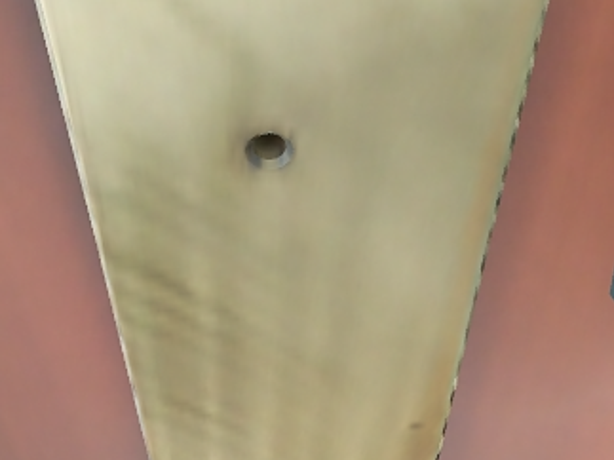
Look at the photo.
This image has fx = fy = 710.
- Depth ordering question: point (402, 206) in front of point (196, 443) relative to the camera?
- yes
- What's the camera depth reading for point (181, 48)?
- 7.1 cm
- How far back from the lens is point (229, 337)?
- 10.6 cm
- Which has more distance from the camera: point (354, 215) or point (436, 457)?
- point (436, 457)
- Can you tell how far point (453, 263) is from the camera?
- 9.7 cm
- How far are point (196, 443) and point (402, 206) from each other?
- 6.3 cm
